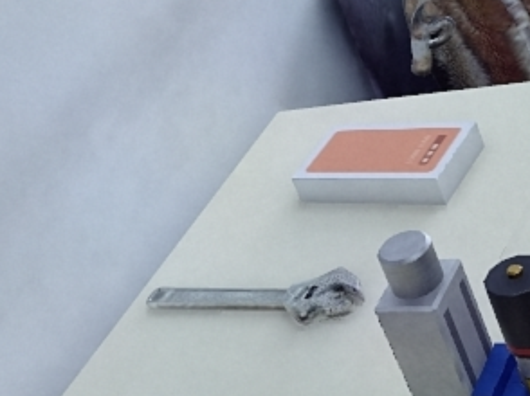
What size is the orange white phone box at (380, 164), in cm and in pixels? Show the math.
Real size ≈ 18.8 cm
Endpoints: (299, 167), (474, 162)
Apparent size = √((474 - 299)² + (167 - 162)²) = 175 px
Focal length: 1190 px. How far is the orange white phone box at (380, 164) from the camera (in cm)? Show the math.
Depth = focal length × real size / apparent size = 1190 × 18.8 / 175 = 127.8 cm
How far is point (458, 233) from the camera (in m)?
1.10
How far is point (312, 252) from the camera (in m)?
1.17
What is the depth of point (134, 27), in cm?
126.0
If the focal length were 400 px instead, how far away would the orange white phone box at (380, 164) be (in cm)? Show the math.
Depth = focal length × real size / apparent size = 400 × 18.8 / 175 = 43.0 cm
